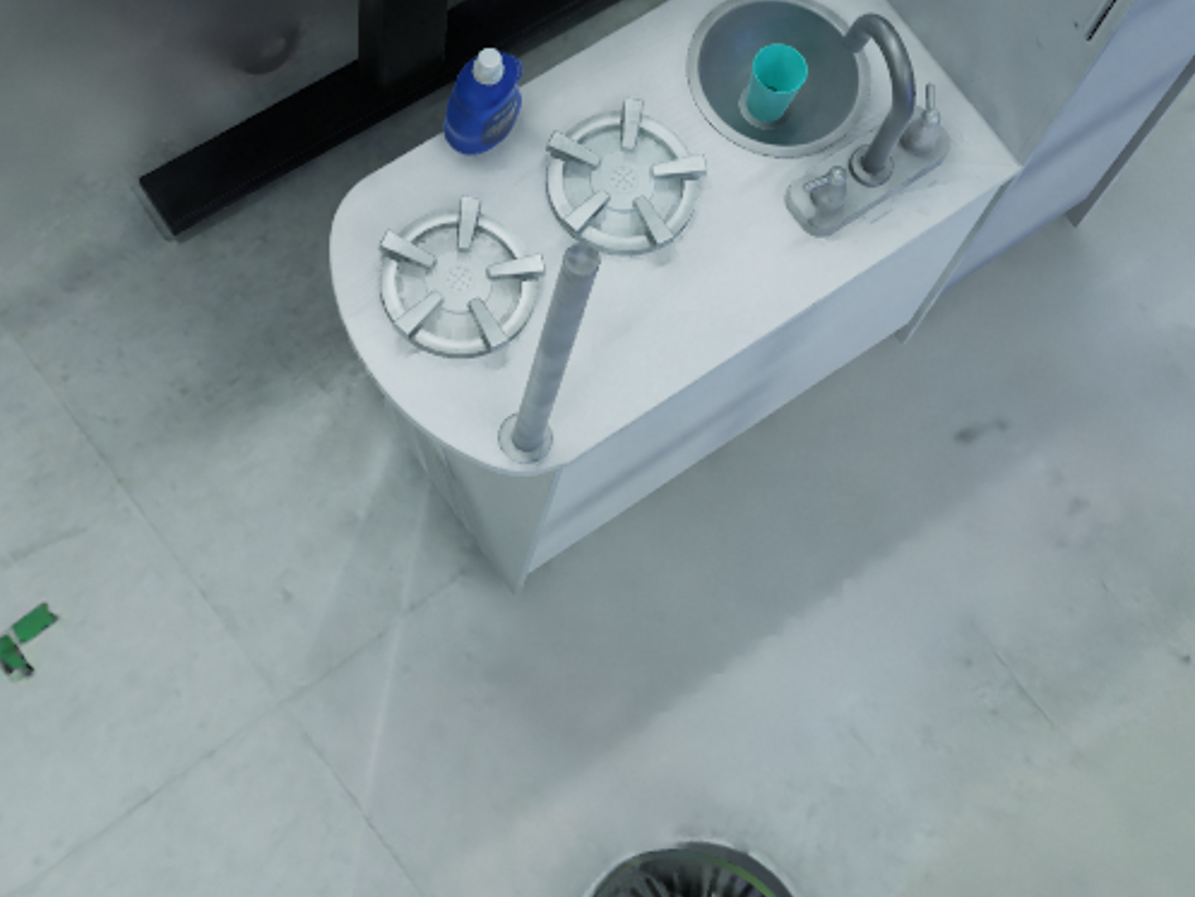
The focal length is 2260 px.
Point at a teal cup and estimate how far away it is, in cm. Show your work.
Location: (763, 102)
Edge pixels: (755, 117), (790, 47)
Span in pixels = √((790 − 755)² + (117 − 47)²) = 78 px
Physical span ≈ 7.3 cm
Depth = focal length × physical span ÷ span in pixels = 2260 × 7.3 ÷ 78 = 211.5 cm
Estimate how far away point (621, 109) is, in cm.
194.6
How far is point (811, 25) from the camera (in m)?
2.031
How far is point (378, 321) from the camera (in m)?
1.869
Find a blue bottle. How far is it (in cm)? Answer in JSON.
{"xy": [486, 116], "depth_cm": 186.5}
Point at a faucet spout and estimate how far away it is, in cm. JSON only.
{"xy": [888, 135], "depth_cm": 187.9}
